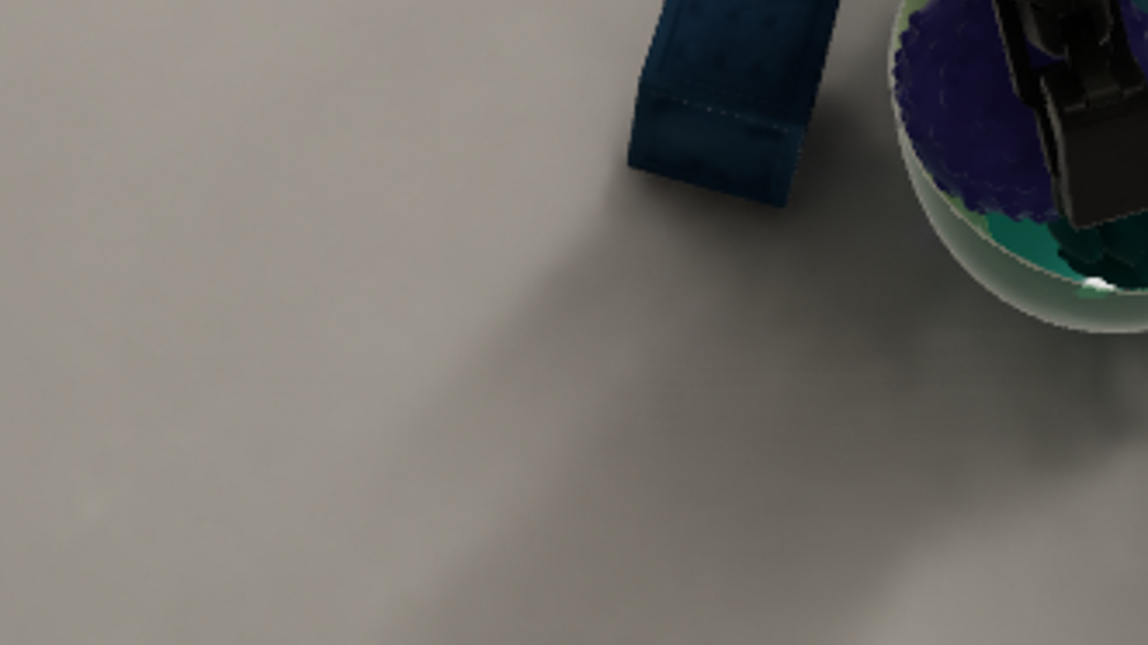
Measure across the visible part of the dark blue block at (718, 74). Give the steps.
Physical span ≈ 5.5 cm
Endpoints: (646, 55), (814, 101)
Span in the image = √((814 - 646)² + (101 - 55)²) = 174 px
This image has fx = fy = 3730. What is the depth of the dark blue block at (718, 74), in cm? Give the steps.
Depth = focal length × physical span / span in the image = 3730 × 5.5 / 174 = 117.9 cm
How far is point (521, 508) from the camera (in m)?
1.155
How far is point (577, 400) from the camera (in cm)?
117.6
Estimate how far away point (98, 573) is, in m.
1.131
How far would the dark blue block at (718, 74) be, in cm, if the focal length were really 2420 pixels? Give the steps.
Depth = focal length × physical span / span in the image = 2420 × 5.5 / 174 = 76.5 cm
